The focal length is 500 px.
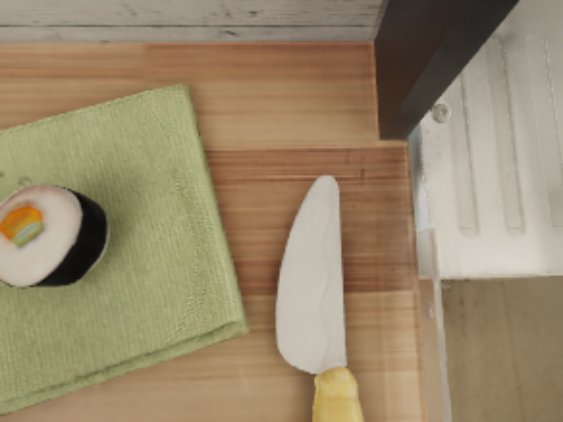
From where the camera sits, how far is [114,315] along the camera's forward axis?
194mm

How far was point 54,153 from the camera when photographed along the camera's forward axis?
0.667 ft

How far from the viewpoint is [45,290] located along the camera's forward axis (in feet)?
0.641

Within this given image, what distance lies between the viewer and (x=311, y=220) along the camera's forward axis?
0.654 ft

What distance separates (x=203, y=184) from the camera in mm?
201

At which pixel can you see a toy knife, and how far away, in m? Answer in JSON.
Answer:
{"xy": [301, 320], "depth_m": 0.190}

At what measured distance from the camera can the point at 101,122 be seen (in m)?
0.205

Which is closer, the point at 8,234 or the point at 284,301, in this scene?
the point at 8,234

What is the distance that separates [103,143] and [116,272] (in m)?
0.052

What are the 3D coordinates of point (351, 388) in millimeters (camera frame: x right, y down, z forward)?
(25, 63, 181)

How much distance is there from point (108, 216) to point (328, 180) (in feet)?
0.287

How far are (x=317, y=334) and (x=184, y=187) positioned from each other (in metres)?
0.077

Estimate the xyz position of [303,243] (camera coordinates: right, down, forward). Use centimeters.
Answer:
(0.9, 1.3, 19.7)

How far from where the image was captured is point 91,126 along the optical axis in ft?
0.672

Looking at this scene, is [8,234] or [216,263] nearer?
[8,234]

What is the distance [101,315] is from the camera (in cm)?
19.4

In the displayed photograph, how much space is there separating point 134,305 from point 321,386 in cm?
7.6
